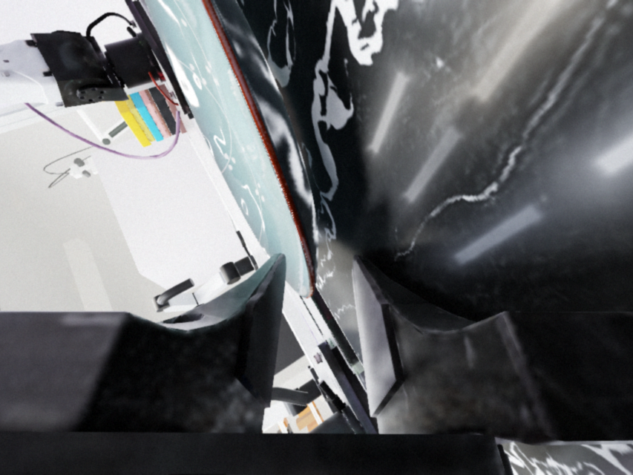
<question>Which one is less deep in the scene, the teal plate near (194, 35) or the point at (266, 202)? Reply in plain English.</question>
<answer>For the teal plate near (194, 35) versus the point at (266, 202), closer to the camera is the teal plate near (194, 35).</answer>
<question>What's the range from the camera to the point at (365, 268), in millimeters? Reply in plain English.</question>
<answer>The distance between the lens and the point at (365, 268) is 123 mm.</answer>
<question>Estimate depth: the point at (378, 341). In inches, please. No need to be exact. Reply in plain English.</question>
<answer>The distance from the camera to the point at (378, 341) is 4 in.</answer>
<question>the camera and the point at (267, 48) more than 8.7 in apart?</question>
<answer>no</answer>
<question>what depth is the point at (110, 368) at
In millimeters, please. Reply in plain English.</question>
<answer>The range from the camera to the point at (110, 368) is 33 mm.</answer>
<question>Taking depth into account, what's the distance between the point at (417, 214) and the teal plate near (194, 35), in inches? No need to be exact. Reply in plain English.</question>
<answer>The distance of the point at (417, 214) from the teal plate near (194, 35) is about 7 in.</answer>
